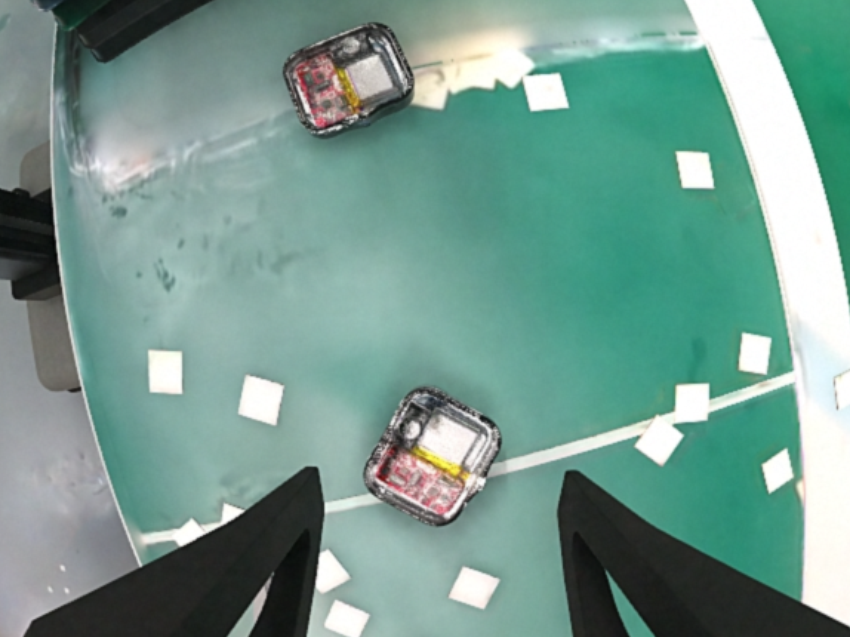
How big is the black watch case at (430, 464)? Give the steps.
Actual size ≈ 4.5 cm
Edge pixels: (403, 512), (466, 403)
Apparent size = sqrt((466 - 403)^2 + (512 - 403)^2) = 126 px
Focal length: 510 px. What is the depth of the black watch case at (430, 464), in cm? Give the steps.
Depth = focal length * actual size / apparent size = 510 * 4.5 / 126 = 18.2 cm
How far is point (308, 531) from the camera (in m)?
0.10
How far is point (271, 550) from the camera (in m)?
0.08
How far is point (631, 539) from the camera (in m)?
0.07
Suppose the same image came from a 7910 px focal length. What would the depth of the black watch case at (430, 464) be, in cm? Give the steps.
Depth = focal length * actual size / apparent size = 7910 * 4.5 / 126 = 282.5 cm
